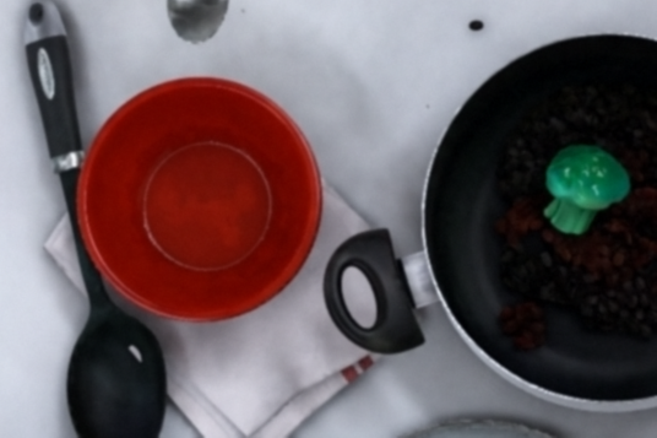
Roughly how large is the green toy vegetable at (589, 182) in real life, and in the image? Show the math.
True size ≈ 5.1 cm
Edge pixels: (559, 208), (615, 161)
Size in the image = √((615 − 559)² + (208 − 161)²) = 73 px
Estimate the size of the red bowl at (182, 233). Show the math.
True size ≈ 16.3 cm
Edge pixels: (198, 77), (198, 321)
Size in the image = 321 − 77 = 244 px
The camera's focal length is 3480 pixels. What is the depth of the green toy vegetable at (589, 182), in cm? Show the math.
Depth = focal length × true size ÷ size in the image = 3480 × 5.1 ÷ 73 = 243.1 cm
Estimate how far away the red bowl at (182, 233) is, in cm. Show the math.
Depth = focal length × true size ÷ size in the image = 3480 × 16.3 ÷ 244 = 232.5 cm
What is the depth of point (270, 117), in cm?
232.8
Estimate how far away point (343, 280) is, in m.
2.360
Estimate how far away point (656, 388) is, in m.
2.323
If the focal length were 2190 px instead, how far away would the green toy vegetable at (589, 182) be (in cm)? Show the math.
Depth = focal length × true size ÷ size in the image = 2190 × 5.1 ÷ 73 = 153.0 cm
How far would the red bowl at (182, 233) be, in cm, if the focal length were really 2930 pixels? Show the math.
Depth = focal length × true size ÷ size in the image = 2930 × 16.3 ÷ 244 = 195.7 cm
